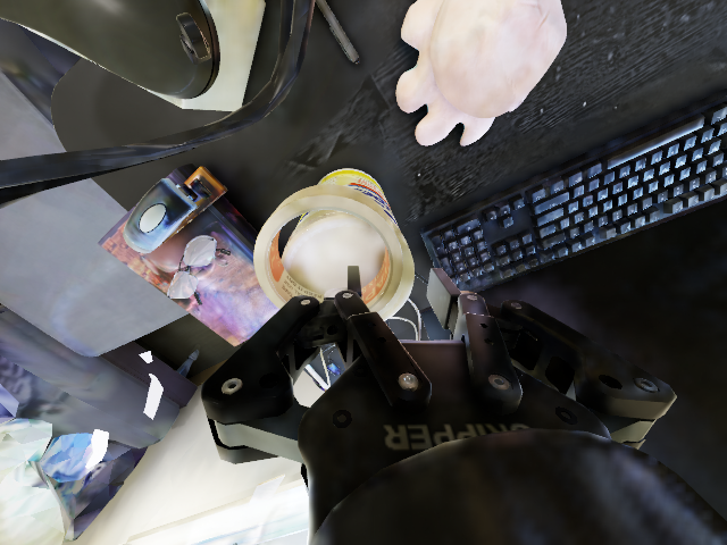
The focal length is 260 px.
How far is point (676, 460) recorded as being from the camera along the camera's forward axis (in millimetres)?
179

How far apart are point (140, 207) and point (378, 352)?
0.288 meters

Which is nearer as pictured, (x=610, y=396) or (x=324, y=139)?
(x=610, y=396)

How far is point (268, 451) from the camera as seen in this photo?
0.073 m

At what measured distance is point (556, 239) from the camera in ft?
1.262

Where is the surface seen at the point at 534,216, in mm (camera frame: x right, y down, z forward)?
(246, -81, 377)

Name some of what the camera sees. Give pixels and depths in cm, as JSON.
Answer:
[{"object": "glasses", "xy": [202, 256], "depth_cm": 34.5}, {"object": "dark thin stick", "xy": [348, 43], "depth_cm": 28.8}]

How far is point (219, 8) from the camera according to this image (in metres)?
0.205

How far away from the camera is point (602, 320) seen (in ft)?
0.870

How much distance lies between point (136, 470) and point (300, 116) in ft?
5.543

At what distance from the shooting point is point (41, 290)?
763 mm

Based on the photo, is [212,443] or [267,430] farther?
[212,443]

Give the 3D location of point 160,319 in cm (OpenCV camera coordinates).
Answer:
(-64.9, 15.1, 83.9)

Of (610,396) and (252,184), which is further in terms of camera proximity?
(252,184)

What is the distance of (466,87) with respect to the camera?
250 mm

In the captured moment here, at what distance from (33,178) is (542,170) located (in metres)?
0.474

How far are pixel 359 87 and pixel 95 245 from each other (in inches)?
32.32

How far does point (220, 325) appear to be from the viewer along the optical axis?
0.431 meters
